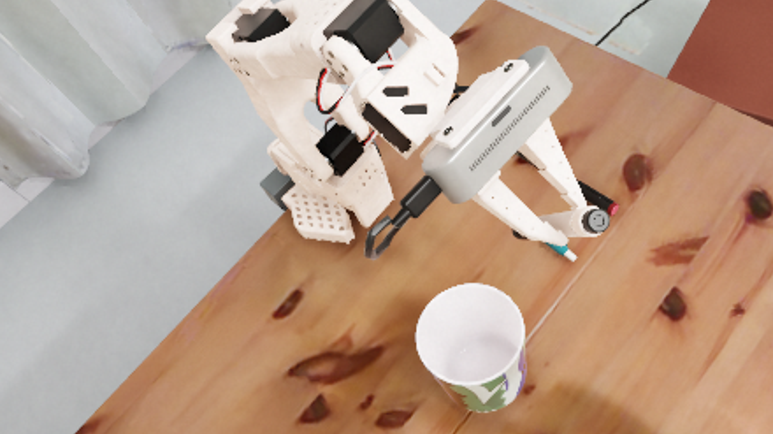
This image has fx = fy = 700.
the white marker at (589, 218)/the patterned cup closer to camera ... The white marker.
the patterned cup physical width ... 8.1 cm.
